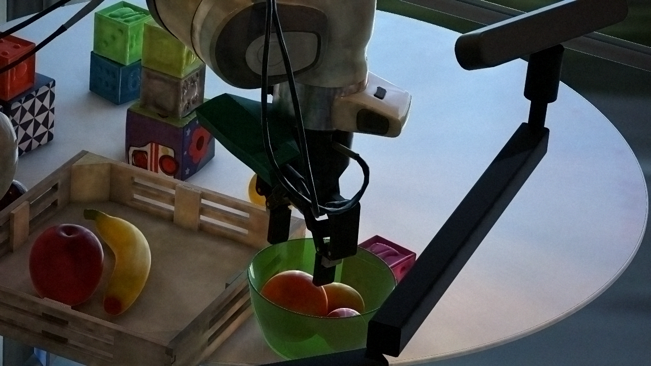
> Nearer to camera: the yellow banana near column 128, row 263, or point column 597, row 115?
the yellow banana near column 128, row 263
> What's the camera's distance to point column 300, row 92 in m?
2.08 metres
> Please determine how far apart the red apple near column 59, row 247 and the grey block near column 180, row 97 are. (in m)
0.32 metres
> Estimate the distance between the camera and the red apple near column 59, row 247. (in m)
2.27 metres
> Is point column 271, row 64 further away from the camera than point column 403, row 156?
no
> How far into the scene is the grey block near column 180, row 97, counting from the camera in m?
2.52 metres
